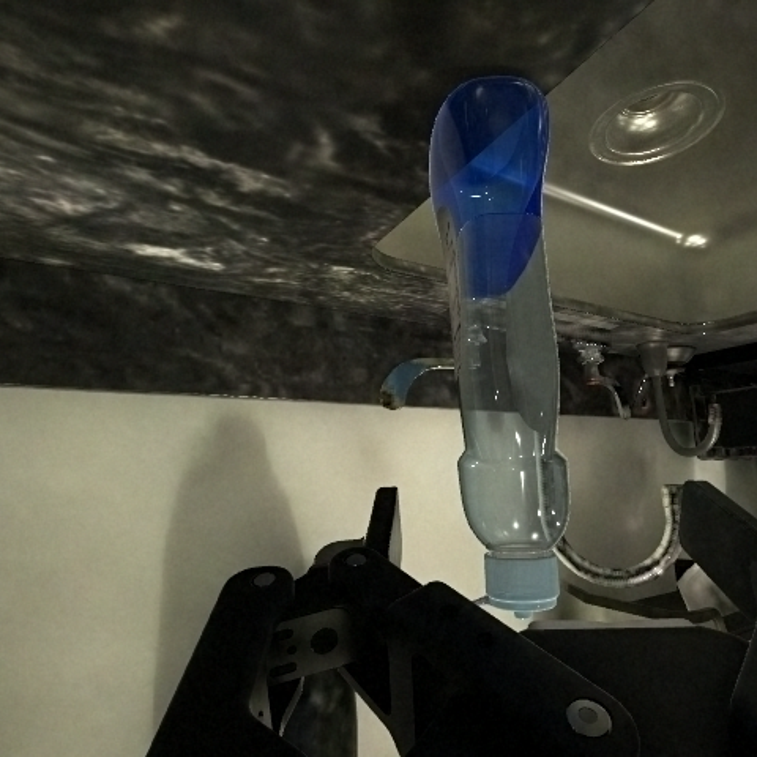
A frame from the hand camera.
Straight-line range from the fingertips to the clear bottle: 8.1 centimetres.
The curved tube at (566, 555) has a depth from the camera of 54.2 centimetres.
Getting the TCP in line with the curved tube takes 11.8 centimetres to the right and 23.3 centimetres down.
